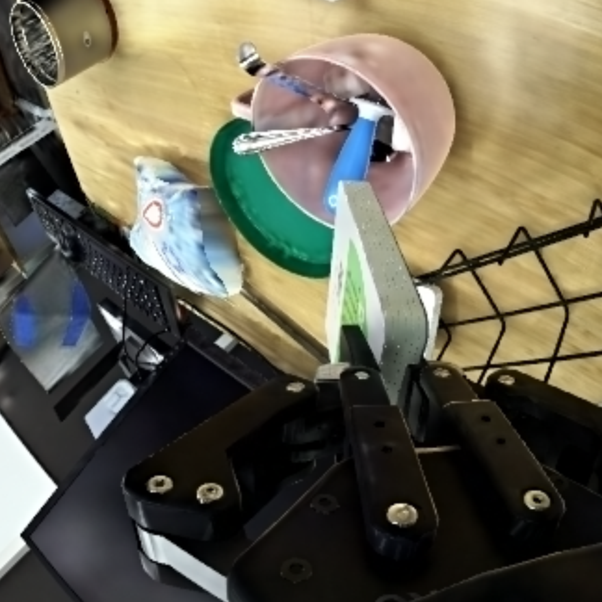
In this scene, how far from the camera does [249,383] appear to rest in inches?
25.86

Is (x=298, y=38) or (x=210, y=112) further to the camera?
(x=210, y=112)

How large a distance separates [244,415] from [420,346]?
5.7cm

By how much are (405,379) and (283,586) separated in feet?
0.278

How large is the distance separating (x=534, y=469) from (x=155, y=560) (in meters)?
0.078

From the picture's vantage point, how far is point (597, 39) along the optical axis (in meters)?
0.209

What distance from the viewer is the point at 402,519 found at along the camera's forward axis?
71 millimetres

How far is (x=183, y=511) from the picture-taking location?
78 mm

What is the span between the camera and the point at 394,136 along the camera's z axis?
293mm

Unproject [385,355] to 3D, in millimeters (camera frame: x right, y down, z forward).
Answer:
(25, 16, 136)

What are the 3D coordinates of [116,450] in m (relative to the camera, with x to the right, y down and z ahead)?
(-0.267, 0.218, 0.632)

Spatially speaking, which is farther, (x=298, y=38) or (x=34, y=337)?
(x=34, y=337)

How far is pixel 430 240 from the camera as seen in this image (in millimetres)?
401

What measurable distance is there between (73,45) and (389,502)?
52.9 cm

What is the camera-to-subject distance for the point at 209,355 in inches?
27.06

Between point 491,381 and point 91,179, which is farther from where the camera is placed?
point 91,179

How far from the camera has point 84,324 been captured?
39.94 inches
